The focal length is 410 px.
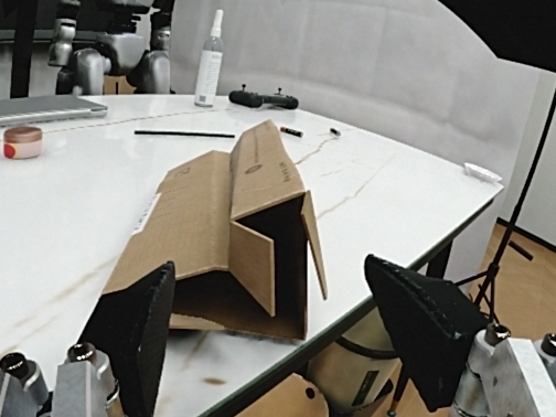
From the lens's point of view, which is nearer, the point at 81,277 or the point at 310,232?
the point at 310,232

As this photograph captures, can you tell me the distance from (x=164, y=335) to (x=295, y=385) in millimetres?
876

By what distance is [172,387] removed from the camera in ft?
0.49

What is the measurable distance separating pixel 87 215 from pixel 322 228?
0.623 ft

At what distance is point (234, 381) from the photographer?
16.2 centimetres

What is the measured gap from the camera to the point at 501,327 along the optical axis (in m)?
0.07

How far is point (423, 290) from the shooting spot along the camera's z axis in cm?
9.4

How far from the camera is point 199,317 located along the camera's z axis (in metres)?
0.19

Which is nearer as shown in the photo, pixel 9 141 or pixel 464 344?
pixel 464 344

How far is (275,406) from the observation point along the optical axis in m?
0.92

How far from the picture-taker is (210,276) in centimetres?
22.8

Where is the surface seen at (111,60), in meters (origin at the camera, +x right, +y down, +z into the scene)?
(-0.432, -0.410, 0.991)

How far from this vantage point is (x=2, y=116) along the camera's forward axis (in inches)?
18.93

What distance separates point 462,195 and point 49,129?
632mm

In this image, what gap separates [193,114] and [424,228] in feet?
1.70

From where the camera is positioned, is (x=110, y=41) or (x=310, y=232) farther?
(x=110, y=41)

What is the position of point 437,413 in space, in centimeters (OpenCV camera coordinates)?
(53.8, 65.1, 115.7)

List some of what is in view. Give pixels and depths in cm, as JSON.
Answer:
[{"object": "dark gray remote controller", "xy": [273, 98], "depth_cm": 104.3}, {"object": "brown cardboard box", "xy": [242, 252], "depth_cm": 16.0}, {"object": "spray bottle", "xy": [212, 43], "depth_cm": 82.5}]
